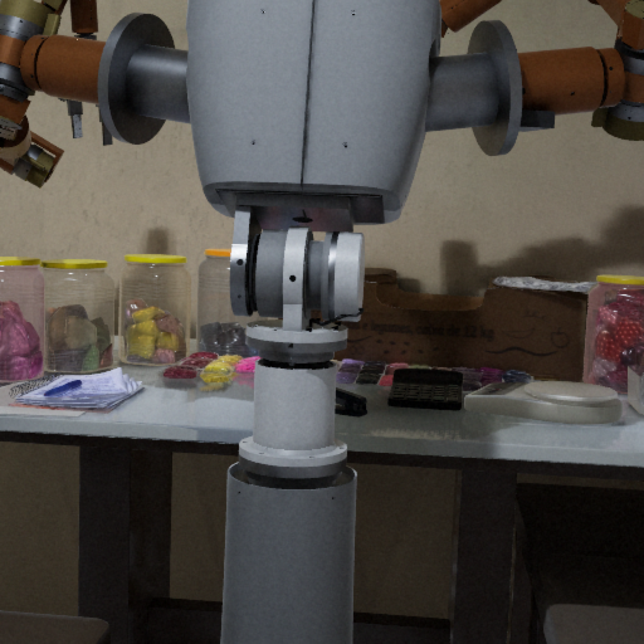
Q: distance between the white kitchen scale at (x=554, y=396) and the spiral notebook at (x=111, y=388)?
As the crow flies, the white kitchen scale at (x=554, y=396) to the spiral notebook at (x=111, y=388) is 0.69 m.
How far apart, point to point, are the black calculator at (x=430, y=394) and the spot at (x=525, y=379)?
As the crow flies, the black calculator at (x=430, y=394) to the spot at (x=525, y=379) is 0.27 m.
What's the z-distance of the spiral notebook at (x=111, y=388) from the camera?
From the viewpoint of this photo, the spiral notebook at (x=111, y=388) is 1.70 m away.
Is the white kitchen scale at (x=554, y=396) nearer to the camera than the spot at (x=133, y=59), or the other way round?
Of the spot at (x=133, y=59) and the white kitchen scale at (x=554, y=396), the shallower in depth is the spot at (x=133, y=59).
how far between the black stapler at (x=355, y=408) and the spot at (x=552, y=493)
Measured point to point, the black stapler at (x=355, y=408) and the spot at (x=552, y=493) are 0.84 m apart.
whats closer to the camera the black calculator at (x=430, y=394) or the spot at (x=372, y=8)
Checking the black calculator at (x=430, y=394) against the spot at (x=372, y=8), the one with less depth is the spot at (x=372, y=8).
